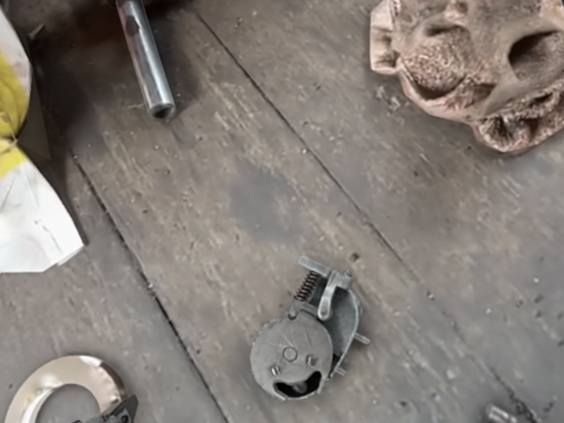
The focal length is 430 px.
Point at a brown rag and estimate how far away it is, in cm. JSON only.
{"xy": [509, 58], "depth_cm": 33.5}
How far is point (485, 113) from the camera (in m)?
0.35
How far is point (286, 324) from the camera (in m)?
0.30
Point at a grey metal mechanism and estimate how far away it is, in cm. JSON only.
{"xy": [319, 345], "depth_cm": 29.8}
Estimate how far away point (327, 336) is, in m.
0.30
